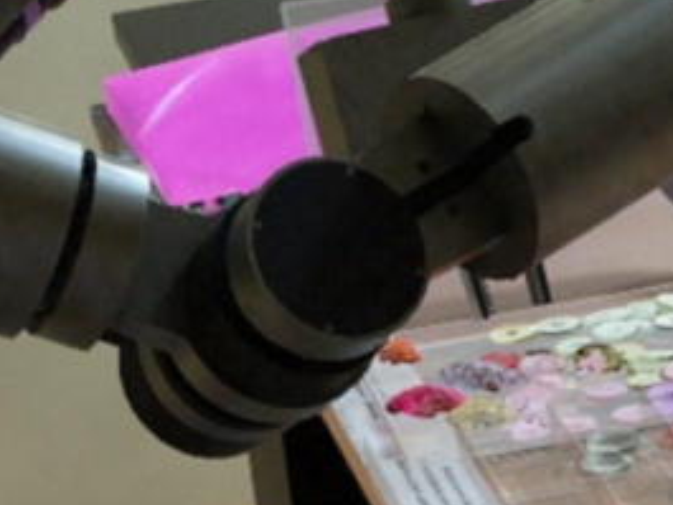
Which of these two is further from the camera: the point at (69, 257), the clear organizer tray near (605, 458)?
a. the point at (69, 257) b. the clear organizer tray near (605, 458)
b

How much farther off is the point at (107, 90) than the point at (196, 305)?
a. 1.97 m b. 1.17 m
b

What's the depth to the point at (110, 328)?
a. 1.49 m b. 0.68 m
a

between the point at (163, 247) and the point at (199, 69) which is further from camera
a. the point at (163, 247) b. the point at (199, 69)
b

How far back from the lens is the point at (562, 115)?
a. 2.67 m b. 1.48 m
b

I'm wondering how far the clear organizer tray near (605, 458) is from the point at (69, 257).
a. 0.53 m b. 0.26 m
a

